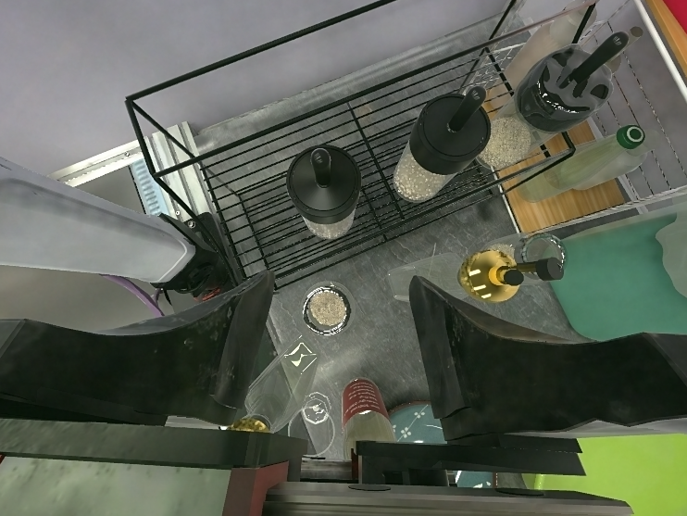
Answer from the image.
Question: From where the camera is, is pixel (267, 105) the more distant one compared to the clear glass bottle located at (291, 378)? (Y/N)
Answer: Y

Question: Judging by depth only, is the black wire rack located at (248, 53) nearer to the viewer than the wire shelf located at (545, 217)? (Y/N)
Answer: Y

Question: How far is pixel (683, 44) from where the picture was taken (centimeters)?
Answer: 21.6 centimeters

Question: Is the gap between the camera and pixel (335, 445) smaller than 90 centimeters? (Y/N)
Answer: Y

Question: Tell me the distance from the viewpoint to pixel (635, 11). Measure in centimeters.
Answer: 39.0 centimeters

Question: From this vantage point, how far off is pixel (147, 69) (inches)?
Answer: 14.3 inches

